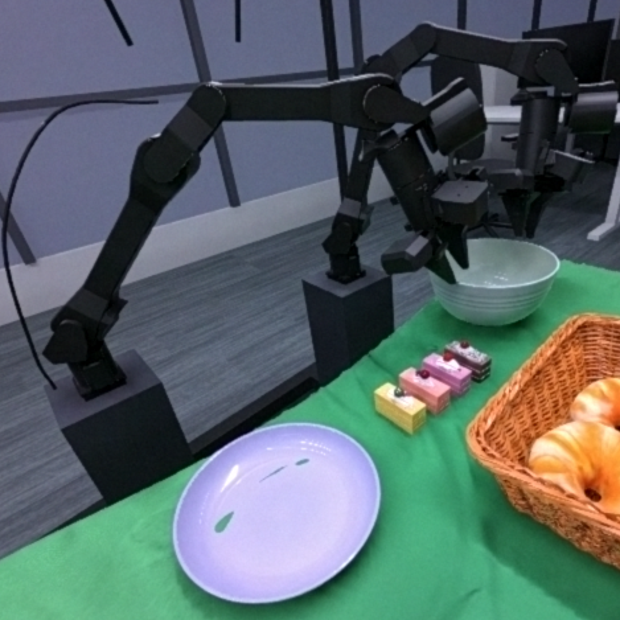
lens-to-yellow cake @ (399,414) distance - 0.485 m
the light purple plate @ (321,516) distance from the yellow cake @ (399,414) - 0.148 m
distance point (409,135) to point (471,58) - 0.247 m
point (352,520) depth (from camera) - 0.392 m
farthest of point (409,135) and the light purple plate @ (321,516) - point (409,135)
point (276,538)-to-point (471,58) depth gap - 0.245 m
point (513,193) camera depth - 0.643 m
